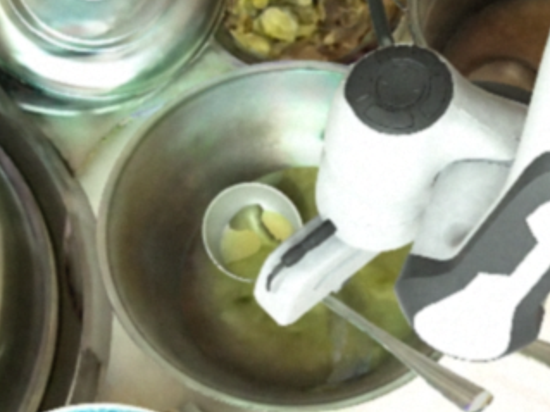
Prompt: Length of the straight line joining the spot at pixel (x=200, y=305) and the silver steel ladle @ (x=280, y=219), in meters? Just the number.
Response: 0.11

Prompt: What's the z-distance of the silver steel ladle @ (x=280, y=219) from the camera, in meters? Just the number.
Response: 1.86

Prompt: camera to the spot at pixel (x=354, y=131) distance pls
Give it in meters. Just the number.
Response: 1.40

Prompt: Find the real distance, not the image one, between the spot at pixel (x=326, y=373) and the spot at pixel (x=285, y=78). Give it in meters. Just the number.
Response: 0.26

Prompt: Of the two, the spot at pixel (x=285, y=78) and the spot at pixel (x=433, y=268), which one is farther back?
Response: spot at pixel (x=285, y=78)

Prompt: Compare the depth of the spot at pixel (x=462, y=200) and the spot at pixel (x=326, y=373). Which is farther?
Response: spot at pixel (x=326, y=373)

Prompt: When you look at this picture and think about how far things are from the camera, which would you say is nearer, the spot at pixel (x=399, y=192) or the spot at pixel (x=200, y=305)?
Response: spot at pixel (x=399, y=192)

